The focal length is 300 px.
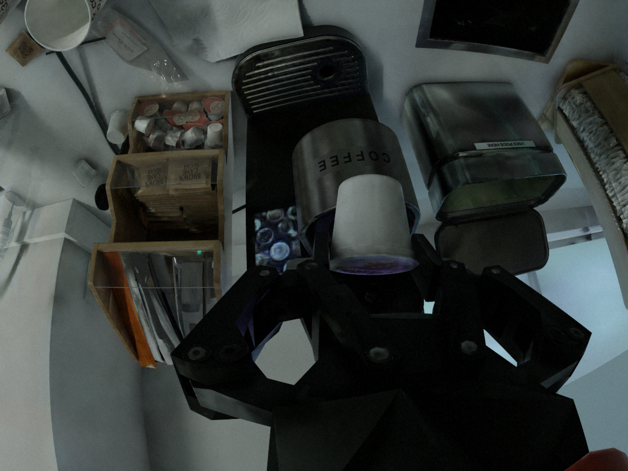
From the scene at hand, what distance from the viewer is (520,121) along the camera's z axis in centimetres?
40.4

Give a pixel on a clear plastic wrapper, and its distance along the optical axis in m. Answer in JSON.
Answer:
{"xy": [136, 47], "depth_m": 0.326}

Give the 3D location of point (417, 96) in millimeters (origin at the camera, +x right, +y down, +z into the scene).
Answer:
(174, -234, 457)

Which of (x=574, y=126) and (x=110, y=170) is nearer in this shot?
(x=110, y=170)

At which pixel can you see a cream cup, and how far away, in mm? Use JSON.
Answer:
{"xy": [194, 138], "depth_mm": 455}

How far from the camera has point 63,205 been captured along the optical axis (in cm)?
62.2

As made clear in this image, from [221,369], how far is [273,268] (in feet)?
0.177

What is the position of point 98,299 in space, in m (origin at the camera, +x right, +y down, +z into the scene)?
(-0.265, 0.078, 0.304)

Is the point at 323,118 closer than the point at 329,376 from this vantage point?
No

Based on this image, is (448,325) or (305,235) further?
(305,235)

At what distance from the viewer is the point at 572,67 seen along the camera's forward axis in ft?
1.232

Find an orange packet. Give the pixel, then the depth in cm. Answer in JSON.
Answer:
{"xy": [141, 338], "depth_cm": 37.9}

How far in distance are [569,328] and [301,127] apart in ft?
1.376

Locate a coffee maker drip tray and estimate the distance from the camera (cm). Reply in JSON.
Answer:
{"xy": [256, 75], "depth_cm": 38.1}

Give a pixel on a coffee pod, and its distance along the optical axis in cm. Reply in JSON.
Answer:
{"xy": [369, 208], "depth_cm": 14.5}

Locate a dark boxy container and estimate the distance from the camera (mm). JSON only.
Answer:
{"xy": [490, 193], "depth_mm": 475}

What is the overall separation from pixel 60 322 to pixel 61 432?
28.2 centimetres

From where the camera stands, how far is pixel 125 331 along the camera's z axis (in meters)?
0.367

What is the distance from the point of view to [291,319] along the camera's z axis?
0.404ft

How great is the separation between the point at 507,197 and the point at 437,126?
0.195m

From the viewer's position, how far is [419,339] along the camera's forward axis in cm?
8.4

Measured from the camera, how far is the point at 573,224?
991mm

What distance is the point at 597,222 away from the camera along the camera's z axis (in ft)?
3.241
